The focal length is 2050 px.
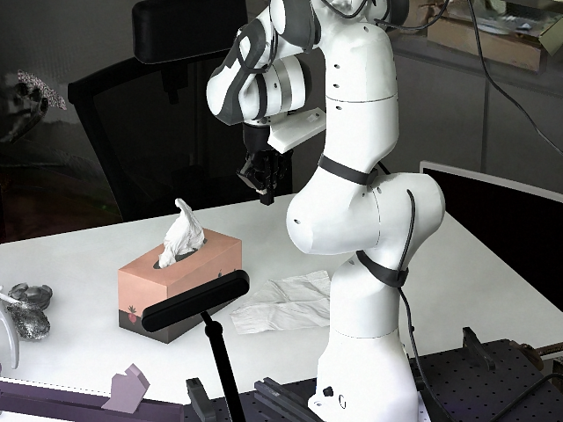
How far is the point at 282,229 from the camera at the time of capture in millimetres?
4220

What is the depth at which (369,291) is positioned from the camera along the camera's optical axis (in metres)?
3.199

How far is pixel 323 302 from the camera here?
3922 millimetres

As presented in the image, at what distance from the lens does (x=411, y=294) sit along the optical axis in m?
3.966

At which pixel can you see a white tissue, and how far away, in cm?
(269, 307), 389.1 cm

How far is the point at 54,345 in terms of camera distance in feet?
12.367

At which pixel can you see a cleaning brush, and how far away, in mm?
[27,328], 3753 mm

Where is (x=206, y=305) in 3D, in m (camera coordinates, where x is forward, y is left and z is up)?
(3.015, 0.111, -0.139)

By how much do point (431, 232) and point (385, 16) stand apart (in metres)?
0.359

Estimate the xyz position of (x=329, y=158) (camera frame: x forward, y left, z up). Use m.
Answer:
(3.135, -0.073, 0.080)

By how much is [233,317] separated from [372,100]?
35.00 inches

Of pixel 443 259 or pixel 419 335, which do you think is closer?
pixel 419 335

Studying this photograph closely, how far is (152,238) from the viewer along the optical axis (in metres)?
4.172

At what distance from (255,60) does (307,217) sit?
14.27 inches

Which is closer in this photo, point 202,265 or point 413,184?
point 413,184

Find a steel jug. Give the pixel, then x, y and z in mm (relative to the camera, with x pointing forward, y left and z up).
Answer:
[6,314], at (3451, 463, -174)

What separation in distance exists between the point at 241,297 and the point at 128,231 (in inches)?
14.53

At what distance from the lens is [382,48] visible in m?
3.083

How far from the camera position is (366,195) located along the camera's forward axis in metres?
3.142
